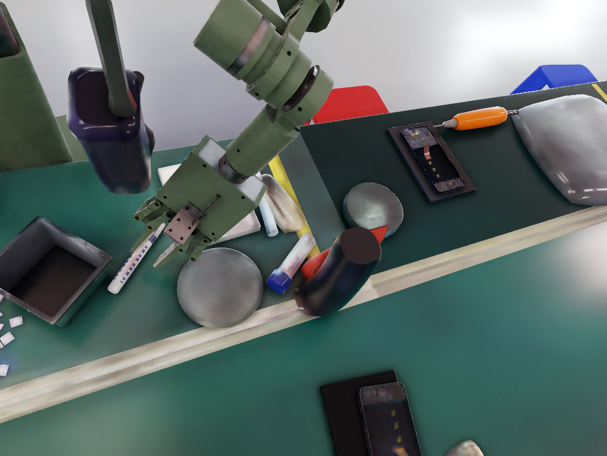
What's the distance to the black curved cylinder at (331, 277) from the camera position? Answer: 54.9 centimetres
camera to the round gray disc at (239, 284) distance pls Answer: 62.6 centimetres
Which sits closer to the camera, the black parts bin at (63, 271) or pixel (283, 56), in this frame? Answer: Pixel (283, 56)
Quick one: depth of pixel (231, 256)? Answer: 65.0 centimetres
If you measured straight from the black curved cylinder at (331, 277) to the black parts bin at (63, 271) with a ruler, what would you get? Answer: 39.6 centimetres
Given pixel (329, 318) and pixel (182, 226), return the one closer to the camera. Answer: Pixel (182, 226)
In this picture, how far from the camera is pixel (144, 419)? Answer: 53.8 centimetres
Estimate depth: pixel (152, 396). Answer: 55.3 centimetres
